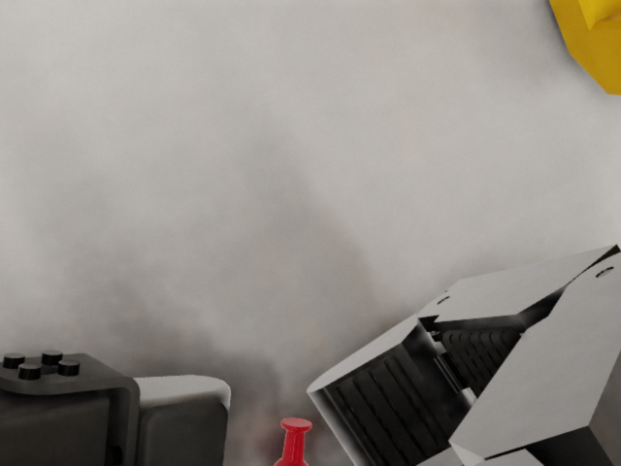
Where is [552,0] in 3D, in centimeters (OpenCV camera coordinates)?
(5.4, -5.2, 19.7)

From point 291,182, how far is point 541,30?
0.232 feet

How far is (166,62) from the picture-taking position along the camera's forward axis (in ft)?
0.625

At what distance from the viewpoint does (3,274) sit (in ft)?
0.625

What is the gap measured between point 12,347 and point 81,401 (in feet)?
0.148

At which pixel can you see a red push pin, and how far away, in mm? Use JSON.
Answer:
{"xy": [298, 434], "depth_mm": 208}

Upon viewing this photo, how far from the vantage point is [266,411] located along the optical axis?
0.212 meters

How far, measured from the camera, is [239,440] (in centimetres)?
21.1

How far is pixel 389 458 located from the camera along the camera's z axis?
6.72 inches

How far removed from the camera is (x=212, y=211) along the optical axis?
0.199 metres

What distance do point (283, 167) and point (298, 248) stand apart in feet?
0.063

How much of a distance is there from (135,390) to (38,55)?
74mm

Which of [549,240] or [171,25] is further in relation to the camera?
[549,240]

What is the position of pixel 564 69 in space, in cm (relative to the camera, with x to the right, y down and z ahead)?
(6.2, -4.0, 21.4)

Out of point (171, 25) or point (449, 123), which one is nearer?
point (171, 25)

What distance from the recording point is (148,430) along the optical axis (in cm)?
16.2

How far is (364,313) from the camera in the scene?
213mm
